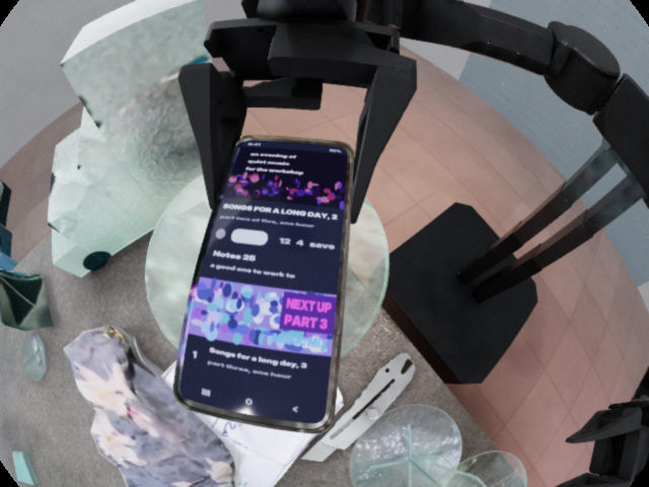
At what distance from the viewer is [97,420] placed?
0.158 meters

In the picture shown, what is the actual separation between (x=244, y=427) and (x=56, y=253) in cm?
33.0

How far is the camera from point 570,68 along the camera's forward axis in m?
0.222

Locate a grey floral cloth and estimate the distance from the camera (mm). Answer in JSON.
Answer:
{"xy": [157, 441], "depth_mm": 166}

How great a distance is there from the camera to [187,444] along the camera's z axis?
0.572 ft

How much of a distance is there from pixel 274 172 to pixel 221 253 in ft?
0.173

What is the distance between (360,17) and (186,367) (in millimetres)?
236

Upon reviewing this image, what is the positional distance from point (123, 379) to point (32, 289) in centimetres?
29.8

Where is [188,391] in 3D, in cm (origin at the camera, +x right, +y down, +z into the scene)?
(-6.0, 6.5, 9.5)

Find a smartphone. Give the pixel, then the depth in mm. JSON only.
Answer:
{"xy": [264, 354], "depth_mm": 105}

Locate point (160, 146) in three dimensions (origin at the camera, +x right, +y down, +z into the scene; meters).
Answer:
(-0.171, -0.101, 0.233)

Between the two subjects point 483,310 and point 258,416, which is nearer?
point 258,416

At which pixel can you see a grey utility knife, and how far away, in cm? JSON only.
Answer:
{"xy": [388, 383], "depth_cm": 28.6}

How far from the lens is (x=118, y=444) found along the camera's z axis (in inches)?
5.90

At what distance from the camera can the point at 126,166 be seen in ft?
0.724

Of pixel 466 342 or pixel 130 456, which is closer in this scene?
pixel 130 456

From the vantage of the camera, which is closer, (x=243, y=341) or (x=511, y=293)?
(x=243, y=341)

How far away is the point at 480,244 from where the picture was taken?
1.020 meters

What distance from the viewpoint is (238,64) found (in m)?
0.140

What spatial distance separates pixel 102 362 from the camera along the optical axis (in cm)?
19.2
